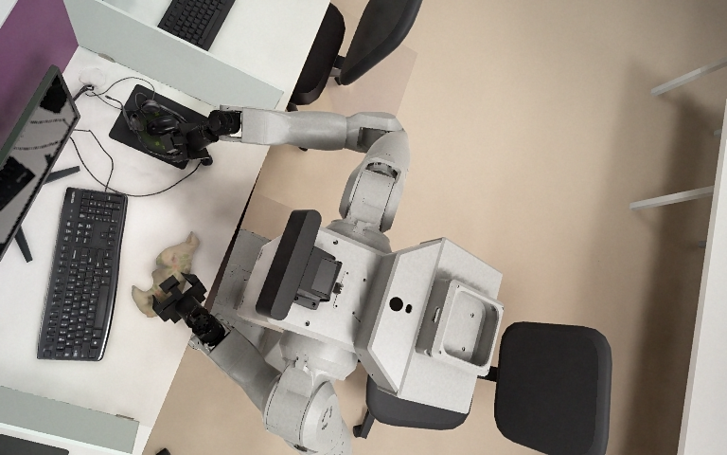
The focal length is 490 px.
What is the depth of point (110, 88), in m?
1.39
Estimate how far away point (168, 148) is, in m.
1.24
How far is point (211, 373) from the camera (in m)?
2.08
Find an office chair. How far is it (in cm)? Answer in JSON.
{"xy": [539, 388], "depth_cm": 172.0}
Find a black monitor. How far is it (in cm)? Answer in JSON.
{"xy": [40, 129], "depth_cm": 105.5}
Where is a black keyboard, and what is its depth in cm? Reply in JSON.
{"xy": [93, 283], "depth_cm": 128.6}
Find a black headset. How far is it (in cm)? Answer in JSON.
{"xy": [134, 119], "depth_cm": 135.3}
